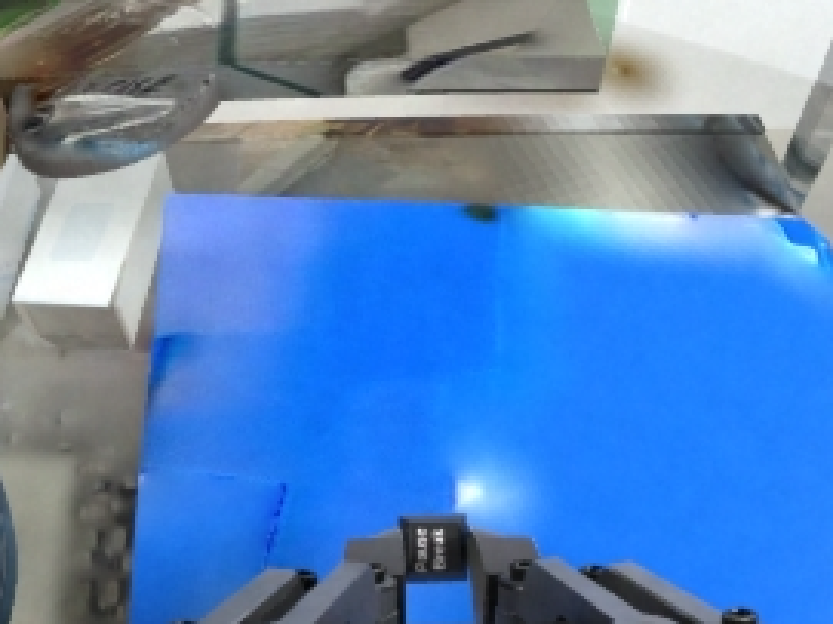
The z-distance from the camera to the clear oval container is 38.0 cm.
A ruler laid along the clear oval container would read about 9.8 cm.
